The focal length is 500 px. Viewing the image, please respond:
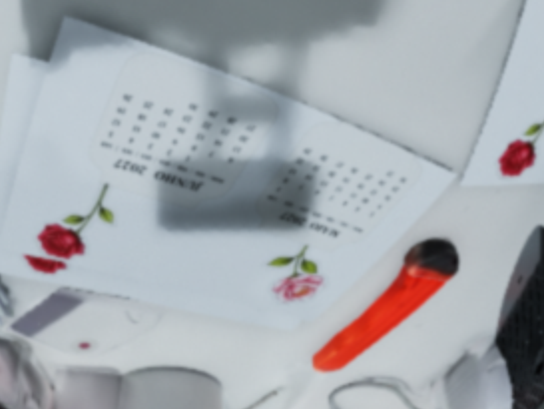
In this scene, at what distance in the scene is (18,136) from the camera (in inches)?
8.18

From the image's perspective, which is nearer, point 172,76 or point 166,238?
point 172,76

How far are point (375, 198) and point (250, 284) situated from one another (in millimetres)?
94

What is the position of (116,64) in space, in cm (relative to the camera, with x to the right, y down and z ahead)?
(-6.2, -5.6, 18.9)

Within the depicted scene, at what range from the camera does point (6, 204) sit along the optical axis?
0.234 metres

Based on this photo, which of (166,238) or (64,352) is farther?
(64,352)

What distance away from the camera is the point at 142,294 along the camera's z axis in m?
0.303

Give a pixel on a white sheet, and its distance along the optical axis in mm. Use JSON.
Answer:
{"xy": [142, 174], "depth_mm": 232}

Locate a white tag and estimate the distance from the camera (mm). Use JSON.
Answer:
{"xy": [102, 324], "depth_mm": 326}

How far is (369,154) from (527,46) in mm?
95

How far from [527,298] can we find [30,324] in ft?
1.069

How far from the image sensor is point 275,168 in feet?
0.795

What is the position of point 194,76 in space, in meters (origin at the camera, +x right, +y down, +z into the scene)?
(-0.031, -0.052, 0.199)

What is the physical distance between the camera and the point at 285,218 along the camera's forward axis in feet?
0.877

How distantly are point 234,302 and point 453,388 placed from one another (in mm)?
258

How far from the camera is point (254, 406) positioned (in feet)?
1.465

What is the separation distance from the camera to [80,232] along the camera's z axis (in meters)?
0.252

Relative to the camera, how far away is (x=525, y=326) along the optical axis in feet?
0.267
